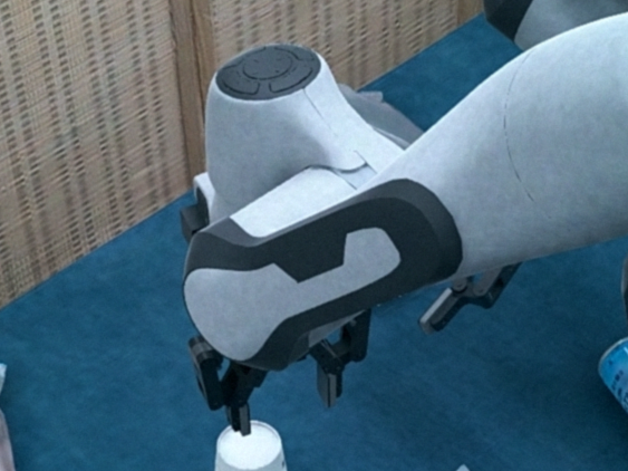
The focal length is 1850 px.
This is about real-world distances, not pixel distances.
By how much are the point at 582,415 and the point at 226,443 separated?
0.346 metres

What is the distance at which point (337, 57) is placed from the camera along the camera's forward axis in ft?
8.218

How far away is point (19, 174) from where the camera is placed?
2.192m

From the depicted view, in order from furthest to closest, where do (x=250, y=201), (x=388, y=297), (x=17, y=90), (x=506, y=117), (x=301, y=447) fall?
(x=17, y=90)
(x=301, y=447)
(x=250, y=201)
(x=388, y=297)
(x=506, y=117)

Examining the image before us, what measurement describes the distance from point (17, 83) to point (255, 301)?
1.082 metres

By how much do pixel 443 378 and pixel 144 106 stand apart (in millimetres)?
731

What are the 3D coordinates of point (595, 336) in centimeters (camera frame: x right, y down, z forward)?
(26.4, 9.5, 173.8)

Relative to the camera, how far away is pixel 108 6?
84.87 inches

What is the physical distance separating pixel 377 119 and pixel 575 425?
412 millimetres

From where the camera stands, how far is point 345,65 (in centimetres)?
252.6

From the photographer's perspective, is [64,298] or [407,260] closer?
[407,260]

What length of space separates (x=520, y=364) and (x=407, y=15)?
95.0 centimetres

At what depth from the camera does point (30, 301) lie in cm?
178.1

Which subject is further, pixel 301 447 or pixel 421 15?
pixel 421 15

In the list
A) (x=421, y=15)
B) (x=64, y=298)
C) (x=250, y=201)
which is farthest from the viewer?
(x=421, y=15)

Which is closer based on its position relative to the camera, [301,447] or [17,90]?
[301,447]

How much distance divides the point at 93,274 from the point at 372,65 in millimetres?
859

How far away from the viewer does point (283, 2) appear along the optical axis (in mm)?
2371

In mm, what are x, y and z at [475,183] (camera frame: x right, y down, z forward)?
(84, -27, 964)

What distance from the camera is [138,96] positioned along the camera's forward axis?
2270 mm

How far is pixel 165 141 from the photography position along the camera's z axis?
234.6cm

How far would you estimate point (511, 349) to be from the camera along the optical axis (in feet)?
5.665

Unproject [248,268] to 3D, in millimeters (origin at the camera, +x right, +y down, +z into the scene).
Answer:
(-39, 19, 1093)
